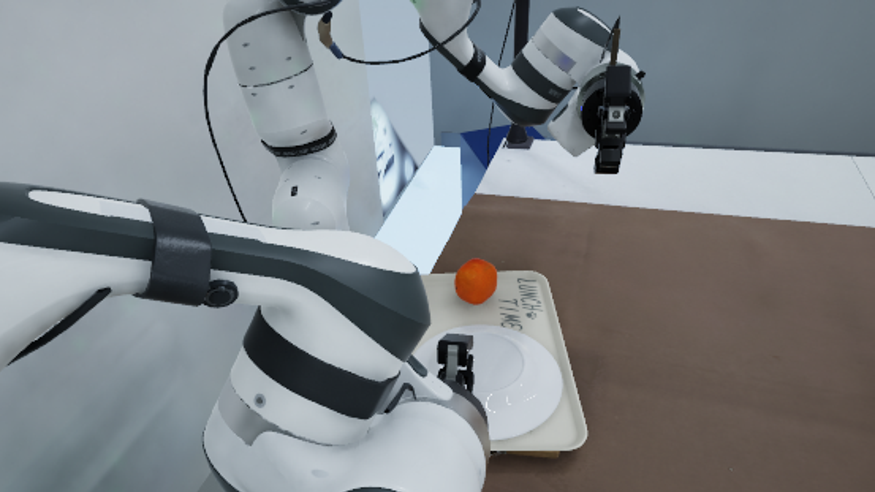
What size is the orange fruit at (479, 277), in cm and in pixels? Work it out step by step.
Real size ≈ 7.3 cm
Edge pixels: (460, 297), (492, 265)
Size in pixels = √((492 − 460)² + (297 − 265)²) = 45 px
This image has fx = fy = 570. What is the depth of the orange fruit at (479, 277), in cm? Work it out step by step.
Distance from the camera = focal length × real size ÷ size in pixels = 570 × 7.3 ÷ 45 = 92.5 cm
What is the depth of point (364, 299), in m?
0.304
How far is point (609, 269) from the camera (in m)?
1.031
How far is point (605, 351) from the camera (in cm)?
87.0
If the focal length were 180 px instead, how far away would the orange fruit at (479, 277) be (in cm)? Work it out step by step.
Distance from the camera = focal length × real size ÷ size in pixels = 180 × 7.3 ÷ 45 = 29.2 cm
